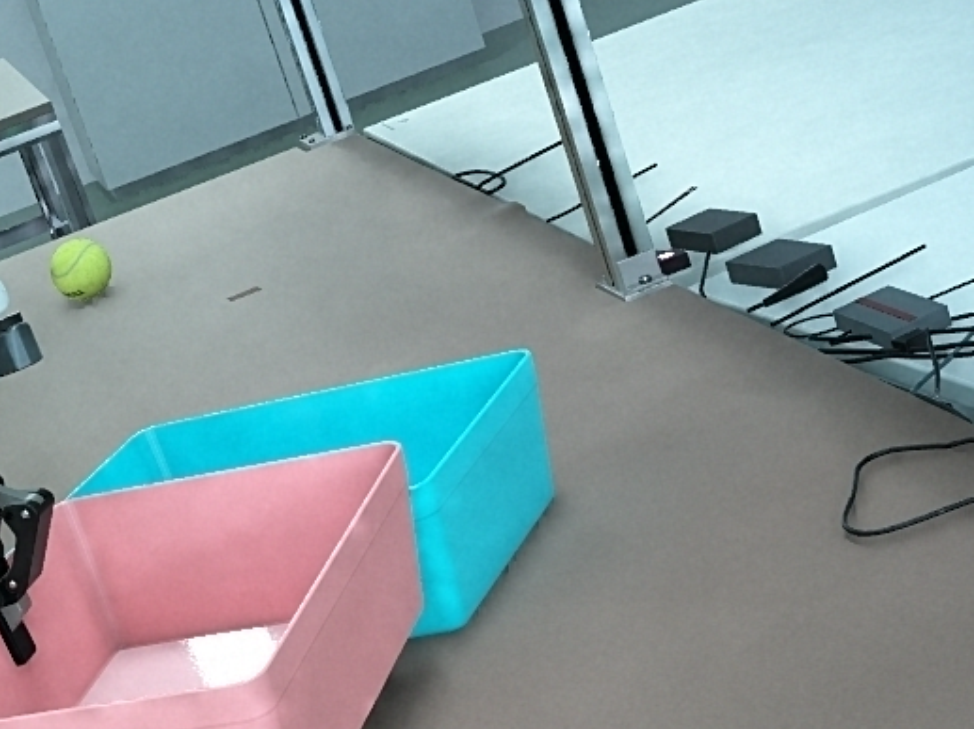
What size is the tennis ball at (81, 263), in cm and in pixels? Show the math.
Actual span ≈ 6.6 cm
Edge pixels: (81, 239), (81, 299)
Apparent span = 299 - 239 = 60 px
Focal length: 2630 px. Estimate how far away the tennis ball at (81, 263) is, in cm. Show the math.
Distance = focal length · actual span / apparent span = 2630 · 6.6 / 60 = 289.3 cm
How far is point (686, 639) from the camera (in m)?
1.531
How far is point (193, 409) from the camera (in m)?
2.361
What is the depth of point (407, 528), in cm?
158.0
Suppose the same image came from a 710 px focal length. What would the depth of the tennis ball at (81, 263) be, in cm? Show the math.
Distance = focal length · actual span / apparent span = 710 · 6.6 / 60 = 78.1 cm
